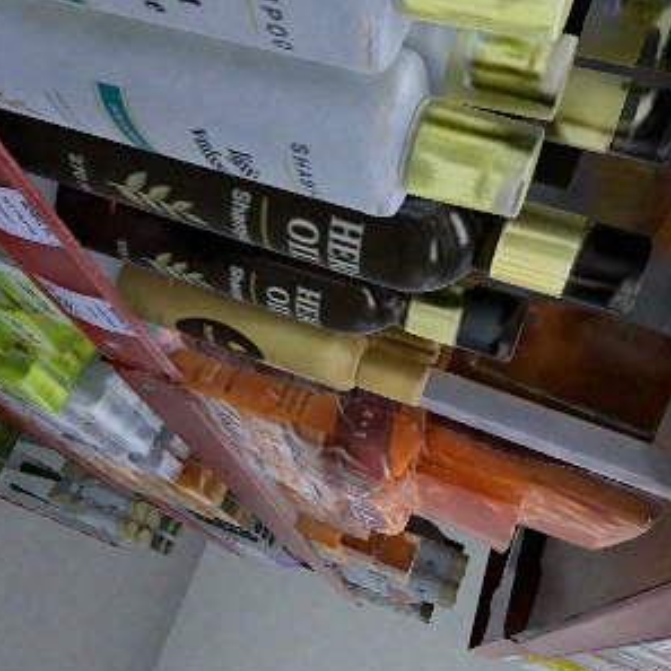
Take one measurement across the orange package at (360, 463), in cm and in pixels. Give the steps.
Actual span ≈ 23.7 cm
Opposite edges: (212, 418), (616, 542)
Span in the image = √((616 - 212)² + (542 - 418)²) = 423 px
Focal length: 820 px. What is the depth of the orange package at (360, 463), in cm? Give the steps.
Depth = focal length × actual span / span in the image = 820 × 23.7 / 423 = 45.9 cm
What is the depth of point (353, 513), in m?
0.583
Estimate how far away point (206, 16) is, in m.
0.162
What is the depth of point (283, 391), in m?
0.454
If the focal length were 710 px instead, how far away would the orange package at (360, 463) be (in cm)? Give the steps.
Depth = focal length × actual span / span in the image = 710 × 23.7 / 423 = 39.8 cm
